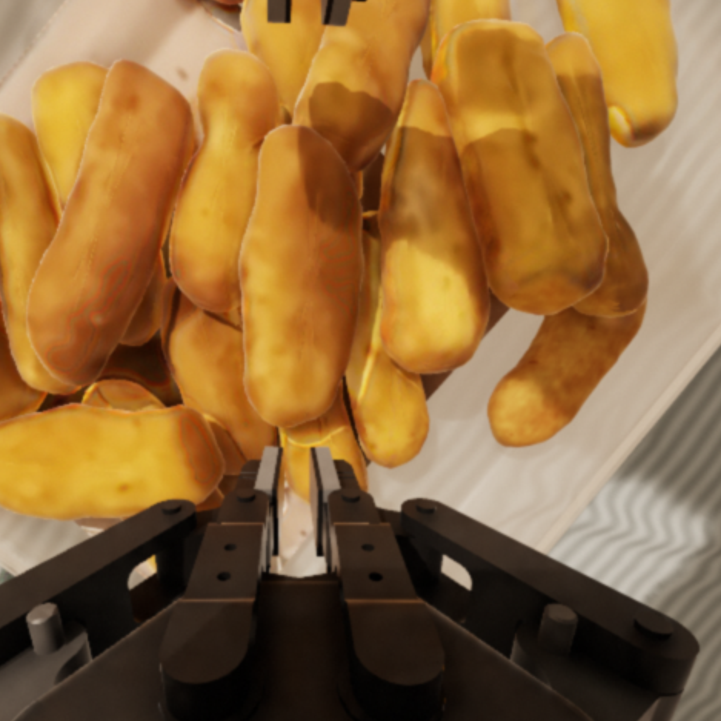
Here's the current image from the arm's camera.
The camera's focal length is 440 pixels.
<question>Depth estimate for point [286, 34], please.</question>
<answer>8.3 inches</answer>
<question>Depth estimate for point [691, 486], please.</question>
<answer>10.8 inches</answer>
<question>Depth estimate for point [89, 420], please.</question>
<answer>6.2 inches</answer>
